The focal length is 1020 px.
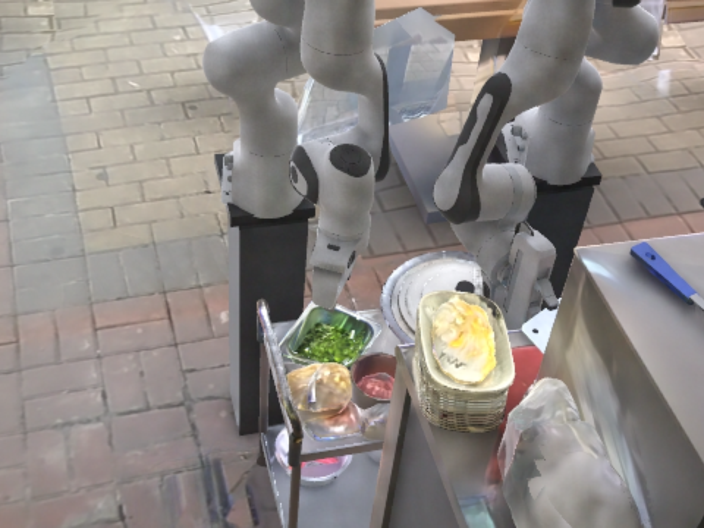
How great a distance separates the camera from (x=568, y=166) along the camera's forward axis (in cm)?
211.3

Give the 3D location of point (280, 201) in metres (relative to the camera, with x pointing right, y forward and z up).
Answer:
(-0.139, 1.978, 0.121)

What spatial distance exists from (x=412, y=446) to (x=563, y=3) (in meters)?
0.725

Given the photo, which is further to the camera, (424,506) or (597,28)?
(597,28)

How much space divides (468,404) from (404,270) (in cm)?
61.3

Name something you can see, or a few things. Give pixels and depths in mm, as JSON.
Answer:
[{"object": "cream container", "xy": [497, 377], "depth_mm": 1440}, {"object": "blue handled utensil", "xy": [676, 285], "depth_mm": 1263}, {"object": "yellow white food", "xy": [468, 342], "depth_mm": 1459}]

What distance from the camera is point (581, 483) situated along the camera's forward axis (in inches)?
47.81

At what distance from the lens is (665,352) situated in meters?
1.193

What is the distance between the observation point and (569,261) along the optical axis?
2.312 m

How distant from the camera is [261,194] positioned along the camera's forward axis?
1961 mm

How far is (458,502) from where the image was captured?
4.575 ft

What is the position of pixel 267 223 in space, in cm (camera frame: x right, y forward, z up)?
(-16.7, 201.0, 8.0)

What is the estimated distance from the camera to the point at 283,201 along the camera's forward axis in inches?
78.01

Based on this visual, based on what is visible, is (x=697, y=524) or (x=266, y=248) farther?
(x=266, y=248)

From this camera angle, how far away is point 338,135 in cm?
173.2

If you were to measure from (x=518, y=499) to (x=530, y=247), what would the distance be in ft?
1.575

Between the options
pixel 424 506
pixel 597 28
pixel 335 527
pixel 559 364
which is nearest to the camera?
pixel 559 364

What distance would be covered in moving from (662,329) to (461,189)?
0.519 meters
